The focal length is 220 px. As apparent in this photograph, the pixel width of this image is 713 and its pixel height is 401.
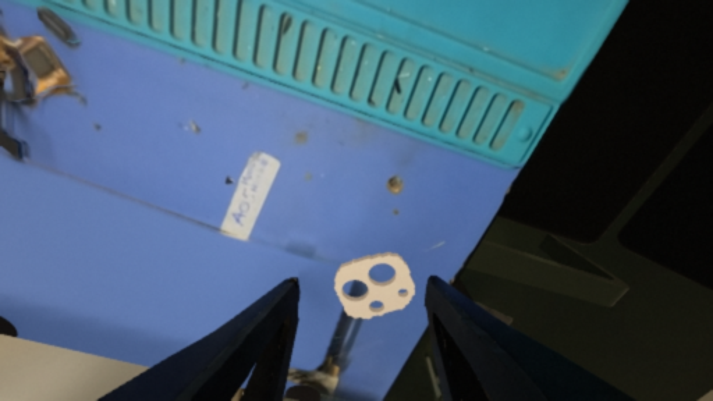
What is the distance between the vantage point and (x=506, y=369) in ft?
0.131

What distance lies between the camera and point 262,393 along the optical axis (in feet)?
0.219

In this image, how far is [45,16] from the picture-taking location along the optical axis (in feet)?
0.216

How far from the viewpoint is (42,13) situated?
6.5cm

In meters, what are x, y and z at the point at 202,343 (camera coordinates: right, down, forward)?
(-0.036, 0.033, 0.050)

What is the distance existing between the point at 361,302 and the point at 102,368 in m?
0.116

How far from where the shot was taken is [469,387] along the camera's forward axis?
0.066 m

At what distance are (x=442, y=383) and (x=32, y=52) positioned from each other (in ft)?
0.564

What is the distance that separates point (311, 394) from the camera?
12.4cm

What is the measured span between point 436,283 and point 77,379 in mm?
151

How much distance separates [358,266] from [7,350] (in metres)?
0.149

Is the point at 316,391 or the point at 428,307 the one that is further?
the point at 316,391

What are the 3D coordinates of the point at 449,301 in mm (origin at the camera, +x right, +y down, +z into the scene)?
(28, 31, 65)

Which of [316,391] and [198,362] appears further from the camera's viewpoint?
[316,391]

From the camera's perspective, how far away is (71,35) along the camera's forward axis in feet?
0.221

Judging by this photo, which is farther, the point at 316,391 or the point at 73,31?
the point at 316,391

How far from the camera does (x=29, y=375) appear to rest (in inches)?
3.36

